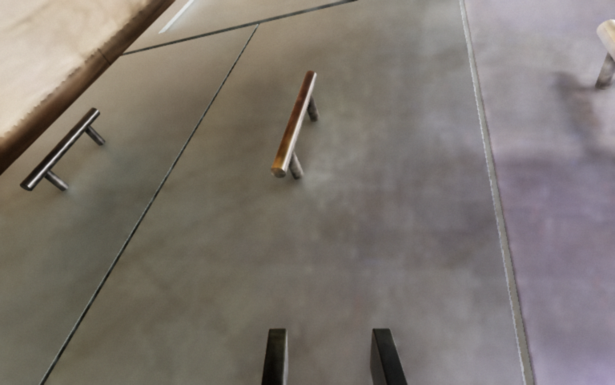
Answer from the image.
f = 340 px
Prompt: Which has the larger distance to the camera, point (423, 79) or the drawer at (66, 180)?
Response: the drawer at (66, 180)

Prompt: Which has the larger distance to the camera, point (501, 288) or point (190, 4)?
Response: point (190, 4)

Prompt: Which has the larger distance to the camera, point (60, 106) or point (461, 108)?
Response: point (60, 106)

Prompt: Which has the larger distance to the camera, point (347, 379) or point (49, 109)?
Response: point (49, 109)

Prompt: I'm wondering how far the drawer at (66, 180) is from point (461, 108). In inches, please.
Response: 17.3 inches

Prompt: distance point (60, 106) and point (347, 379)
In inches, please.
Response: 29.8 inches

